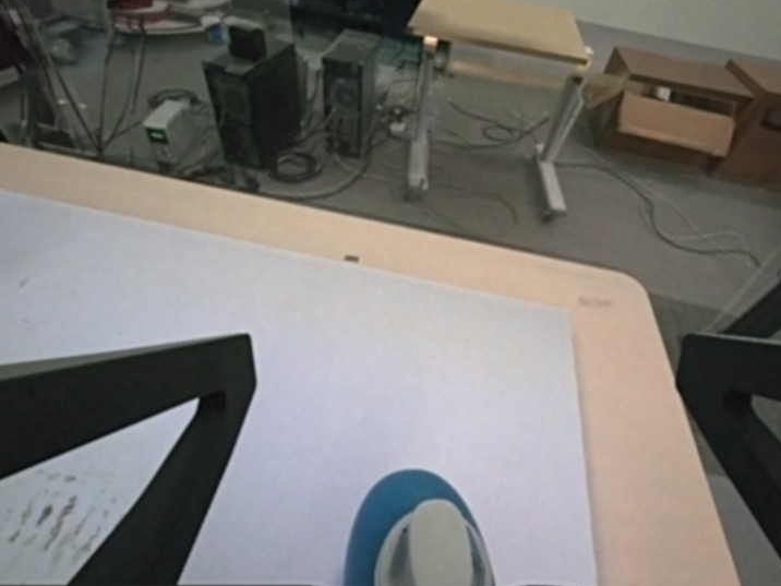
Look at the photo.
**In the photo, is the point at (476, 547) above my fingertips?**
no

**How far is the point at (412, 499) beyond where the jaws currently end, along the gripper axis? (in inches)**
around 1.1 inches

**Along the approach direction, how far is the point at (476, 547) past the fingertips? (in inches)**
around 0.2 inches

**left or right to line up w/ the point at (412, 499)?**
left

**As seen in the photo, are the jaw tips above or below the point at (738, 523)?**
above

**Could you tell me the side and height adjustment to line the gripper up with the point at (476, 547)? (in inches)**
0.2 inches right; 2.6 inches down

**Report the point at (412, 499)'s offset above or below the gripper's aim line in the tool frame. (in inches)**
2.8 inches down

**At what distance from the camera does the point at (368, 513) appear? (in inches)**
around 5.7 inches

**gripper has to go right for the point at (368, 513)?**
no

